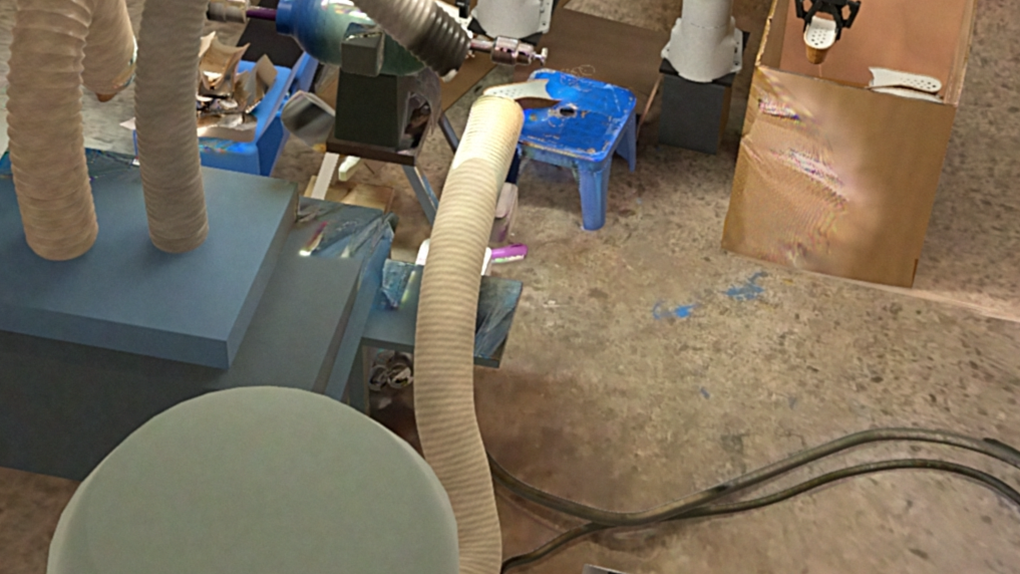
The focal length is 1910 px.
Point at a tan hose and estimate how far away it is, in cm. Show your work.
Location: (455, 249)
Opposite edges: (446, 181), (500, 195)
Span in pixels = √((500 - 446)² + (195 - 181)²) = 56 px
Real span ≈ 10.6 cm
Depth = focal length · real span / span in pixels = 1910 · 10.6 / 56 = 361.5 cm
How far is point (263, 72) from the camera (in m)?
4.30
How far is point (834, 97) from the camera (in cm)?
387.1
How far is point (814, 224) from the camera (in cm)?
408.5
